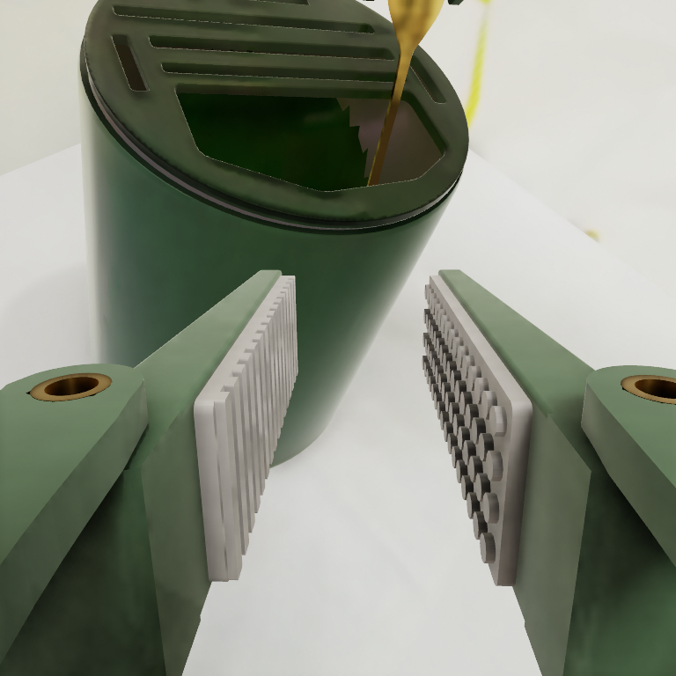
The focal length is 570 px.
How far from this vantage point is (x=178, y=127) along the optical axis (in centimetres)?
17.7

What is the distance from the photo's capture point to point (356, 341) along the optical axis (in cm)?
25.3

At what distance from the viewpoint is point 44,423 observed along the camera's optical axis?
3.9 centimetres

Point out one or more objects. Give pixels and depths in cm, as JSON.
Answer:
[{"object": "gold spoon", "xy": [407, 23], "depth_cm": 20.2}]

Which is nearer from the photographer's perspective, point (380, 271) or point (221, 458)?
point (221, 458)

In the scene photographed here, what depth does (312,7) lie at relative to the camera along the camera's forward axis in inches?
9.35

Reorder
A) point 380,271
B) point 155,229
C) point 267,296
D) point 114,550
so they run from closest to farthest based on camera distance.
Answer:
point 114,550
point 267,296
point 155,229
point 380,271

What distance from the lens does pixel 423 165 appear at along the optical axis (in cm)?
26.2

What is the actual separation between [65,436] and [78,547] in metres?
0.012

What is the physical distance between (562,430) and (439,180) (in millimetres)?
168

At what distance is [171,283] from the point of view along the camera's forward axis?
20.4cm

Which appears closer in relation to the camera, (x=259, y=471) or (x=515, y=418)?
(x=515, y=418)

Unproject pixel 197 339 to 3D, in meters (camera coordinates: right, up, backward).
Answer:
(-0.018, 0.000, -0.073)

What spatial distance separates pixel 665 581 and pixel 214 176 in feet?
0.517

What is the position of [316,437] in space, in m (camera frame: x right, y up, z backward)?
(-0.013, -0.061, -0.346)

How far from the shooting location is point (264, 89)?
202 mm

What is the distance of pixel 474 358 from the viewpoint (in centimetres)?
7.3
